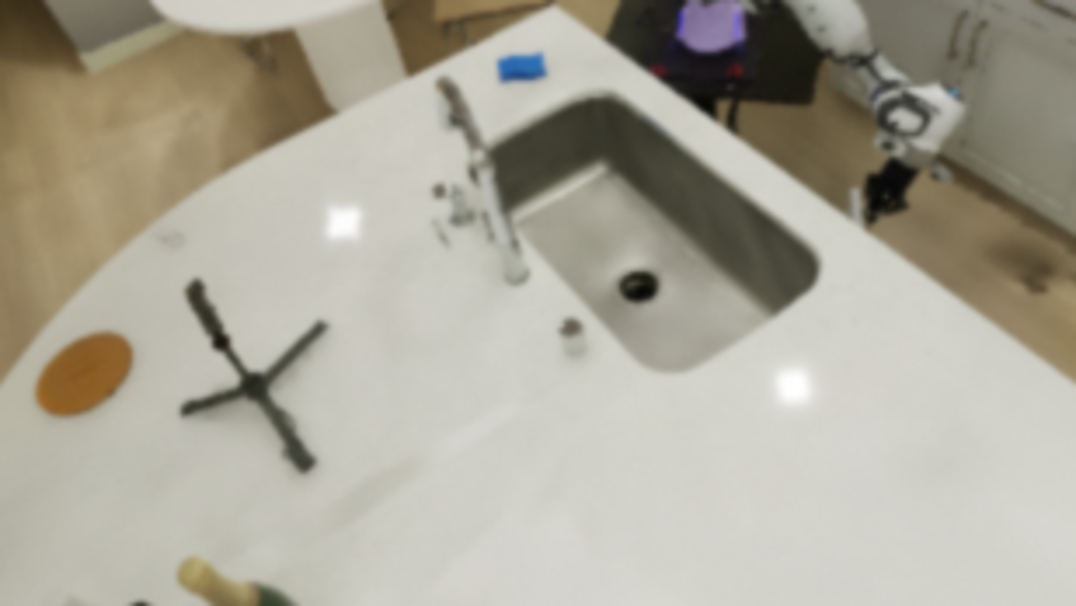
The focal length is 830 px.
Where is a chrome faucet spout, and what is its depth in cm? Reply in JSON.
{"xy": [454, 106], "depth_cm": 135.9}
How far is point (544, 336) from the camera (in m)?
1.493
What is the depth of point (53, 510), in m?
1.406
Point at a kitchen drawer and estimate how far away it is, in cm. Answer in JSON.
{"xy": [1063, 5], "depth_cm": 212.6}
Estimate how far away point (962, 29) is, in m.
2.432
